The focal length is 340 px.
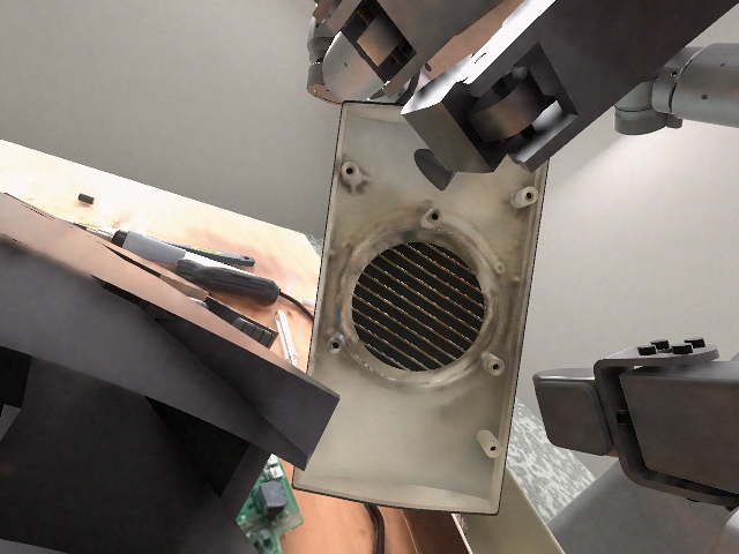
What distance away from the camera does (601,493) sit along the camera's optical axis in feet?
1.33

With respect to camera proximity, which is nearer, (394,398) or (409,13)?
(409,13)

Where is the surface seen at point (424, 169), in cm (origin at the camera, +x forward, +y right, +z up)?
(12.2, 2.0, 3.9)

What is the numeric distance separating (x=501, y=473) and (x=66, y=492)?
12.9cm

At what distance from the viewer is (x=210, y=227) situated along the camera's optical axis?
0.43m

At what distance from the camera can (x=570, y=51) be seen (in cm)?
6.6

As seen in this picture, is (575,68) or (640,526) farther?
(640,526)

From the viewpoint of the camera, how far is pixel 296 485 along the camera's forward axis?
0.12 metres

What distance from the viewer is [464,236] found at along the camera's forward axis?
0.12 m

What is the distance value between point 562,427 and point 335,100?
1.178 feet

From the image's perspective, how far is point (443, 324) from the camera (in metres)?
0.12

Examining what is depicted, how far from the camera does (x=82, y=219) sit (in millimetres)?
318

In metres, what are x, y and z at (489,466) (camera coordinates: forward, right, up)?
(0.120, 0.042, -0.066)

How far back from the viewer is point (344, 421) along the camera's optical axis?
123mm

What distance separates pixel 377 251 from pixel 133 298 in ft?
0.30

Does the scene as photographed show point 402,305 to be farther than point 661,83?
No

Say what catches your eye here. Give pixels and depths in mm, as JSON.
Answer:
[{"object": "long black cable", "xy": [381, 534], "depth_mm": 196}]

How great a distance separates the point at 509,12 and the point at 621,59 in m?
0.10
